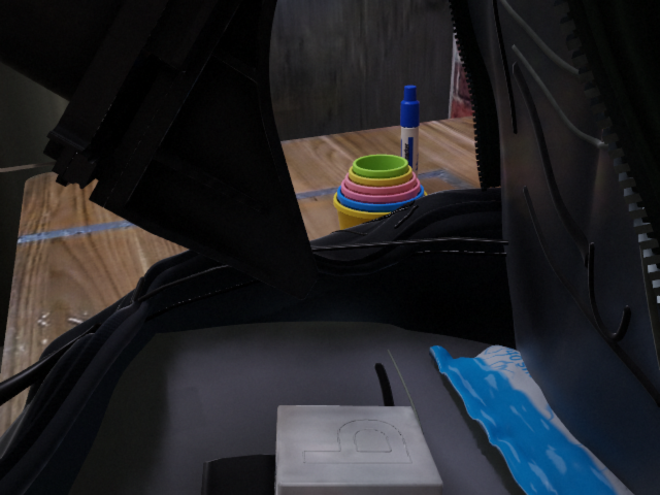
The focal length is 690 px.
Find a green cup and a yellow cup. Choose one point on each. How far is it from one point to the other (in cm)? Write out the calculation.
Green cup: at (365, 163), depth: about 63.2 cm
Yellow cup: at (352, 175), depth: about 60.7 cm
Difference across the image: about 1.9 cm
Depth difference = 63.2 - 60.7 = 2.5 cm
Straight-line distance = sqrt(difference across the image^2 + depth difference^2) = sqrt(1.9^2 + 2.5^2) = 3.1 cm
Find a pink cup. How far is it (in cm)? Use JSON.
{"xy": [359, 198], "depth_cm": 59.7}
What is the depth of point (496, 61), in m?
0.315
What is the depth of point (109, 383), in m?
0.374
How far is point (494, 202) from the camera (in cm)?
40.8
